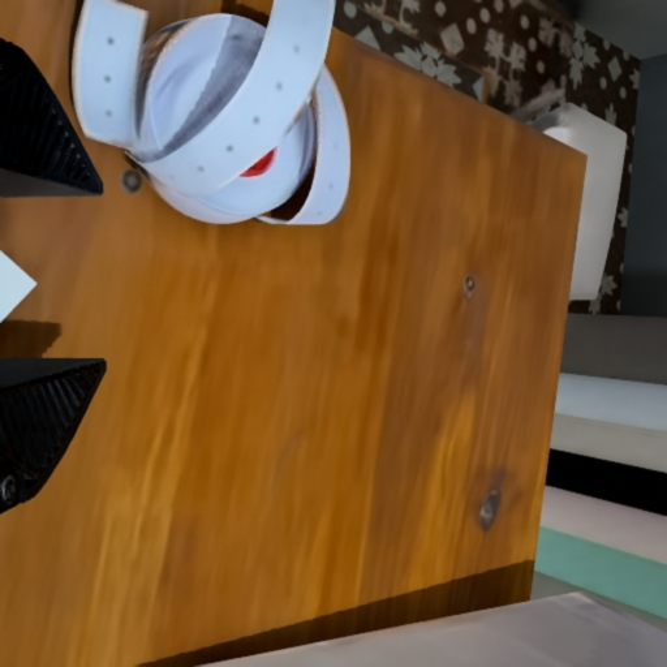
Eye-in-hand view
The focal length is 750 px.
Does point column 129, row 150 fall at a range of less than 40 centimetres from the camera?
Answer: yes
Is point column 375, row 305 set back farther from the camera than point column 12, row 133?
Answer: yes
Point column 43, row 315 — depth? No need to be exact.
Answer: 24 centimetres
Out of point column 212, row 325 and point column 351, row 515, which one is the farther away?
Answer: point column 351, row 515
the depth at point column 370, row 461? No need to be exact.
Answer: 33 centimetres
